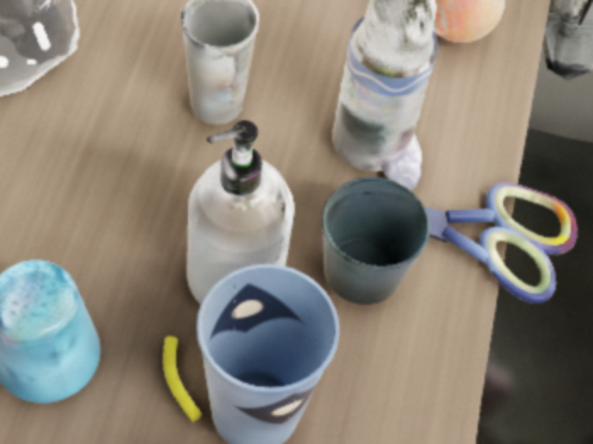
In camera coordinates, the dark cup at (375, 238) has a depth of 896 millimetres.
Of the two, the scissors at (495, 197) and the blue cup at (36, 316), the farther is the scissors.
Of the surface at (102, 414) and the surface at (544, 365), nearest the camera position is the surface at (102, 414).
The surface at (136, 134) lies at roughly 936 millimetres from the camera.
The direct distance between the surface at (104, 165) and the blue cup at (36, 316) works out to 198 millimetres.
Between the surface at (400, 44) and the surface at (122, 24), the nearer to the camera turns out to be the surface at (400, 44).
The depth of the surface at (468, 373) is 855 millimetres.
